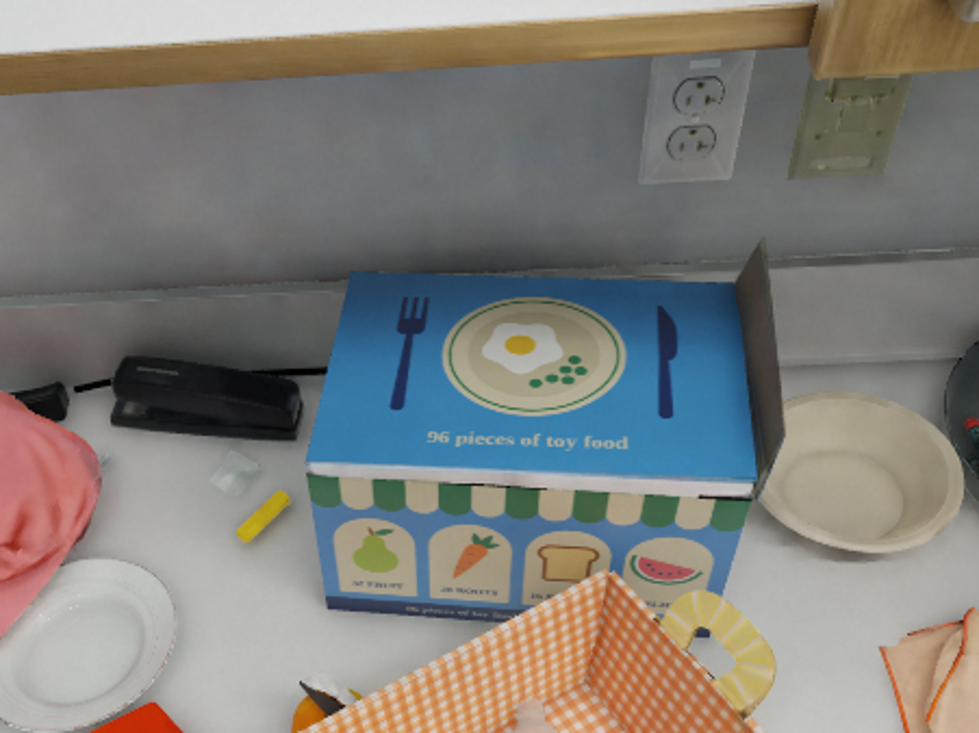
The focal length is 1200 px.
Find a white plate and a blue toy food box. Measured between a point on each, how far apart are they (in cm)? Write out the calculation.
White plate: at (44, 656), depth ≈ 90.0 cm
Blue toy food box: at (472, 504), depth ≈ 78.6 cm
Gap in the image plane ≈ 32.9 cm
Depth gap = 90.0 - 78.6 = 11.4 cm
Distance = √(gap in the image plane² + depth gap²) = √(32.9² + 11.4²) = 34.8 cm
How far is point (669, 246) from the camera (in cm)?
96.1
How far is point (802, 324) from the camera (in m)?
1.005
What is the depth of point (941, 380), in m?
1.005
